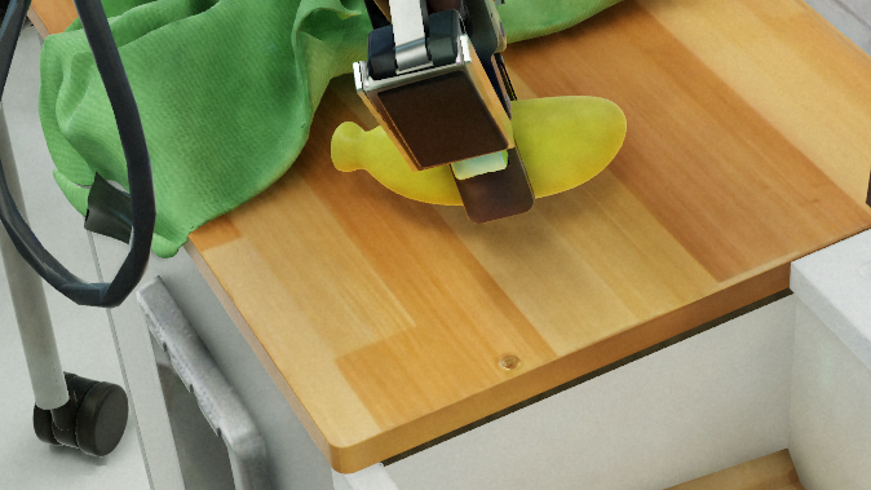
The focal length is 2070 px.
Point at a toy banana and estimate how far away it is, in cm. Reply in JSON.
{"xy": [598, 127], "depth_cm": 66.8}
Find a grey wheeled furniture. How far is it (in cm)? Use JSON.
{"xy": [71, 404], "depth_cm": 138.2}
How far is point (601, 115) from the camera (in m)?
0.670
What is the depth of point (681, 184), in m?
0.695
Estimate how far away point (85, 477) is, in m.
1.407
